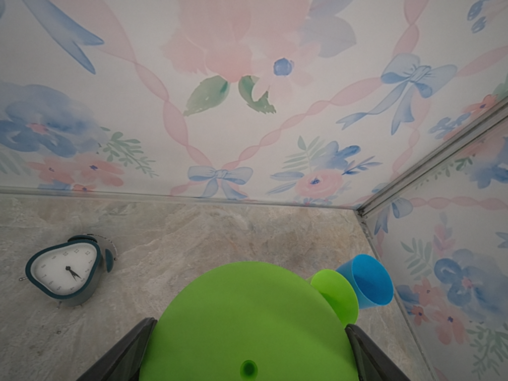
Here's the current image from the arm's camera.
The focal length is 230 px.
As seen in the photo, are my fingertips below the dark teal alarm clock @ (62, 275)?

yes

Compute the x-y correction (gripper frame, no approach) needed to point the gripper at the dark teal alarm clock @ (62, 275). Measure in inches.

10.8 to the left, 6.0 down

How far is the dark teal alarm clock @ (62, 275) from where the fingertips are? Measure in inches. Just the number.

14.5

